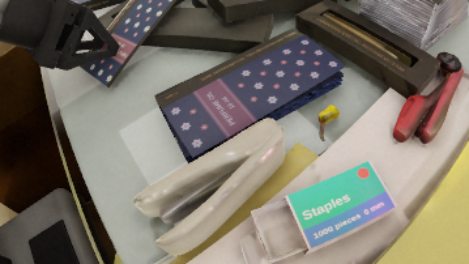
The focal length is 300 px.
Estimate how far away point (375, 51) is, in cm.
26.3
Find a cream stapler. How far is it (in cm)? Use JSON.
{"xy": [192, 186], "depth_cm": 21.1}
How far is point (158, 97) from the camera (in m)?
0.278
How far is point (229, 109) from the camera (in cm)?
25.1
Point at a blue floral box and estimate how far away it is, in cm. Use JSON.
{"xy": [137, 12], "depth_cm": 35.7}
